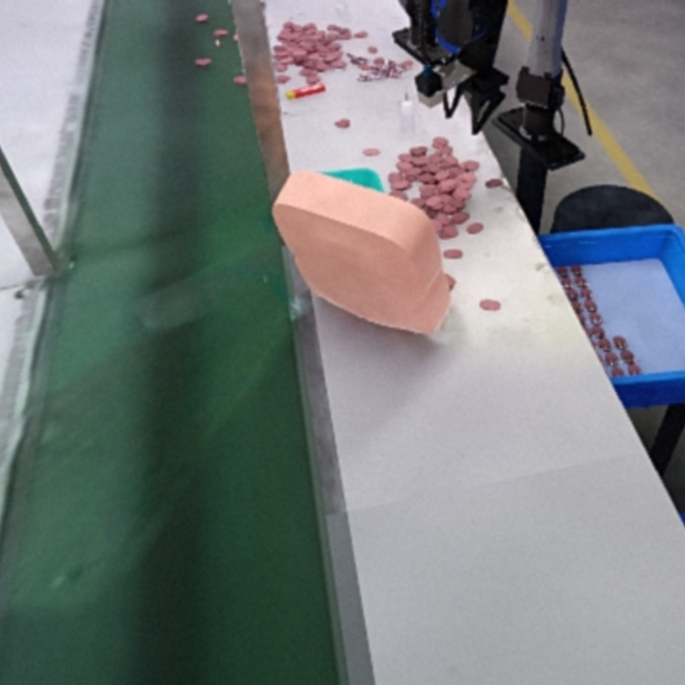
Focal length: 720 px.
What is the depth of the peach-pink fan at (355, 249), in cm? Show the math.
Actual span ≈ 25.6 cm
Edges: (275, 223), (447, 280)
Span in pixels = √((447 − 275)² + (280 − 223)²) = 181 px
Depth = focal length × actual span ÷ span in pixels = 720 × 25.6 ÷ 181 = 101.8 cm
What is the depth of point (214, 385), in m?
1.041
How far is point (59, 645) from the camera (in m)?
0.790
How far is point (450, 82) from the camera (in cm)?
107.9
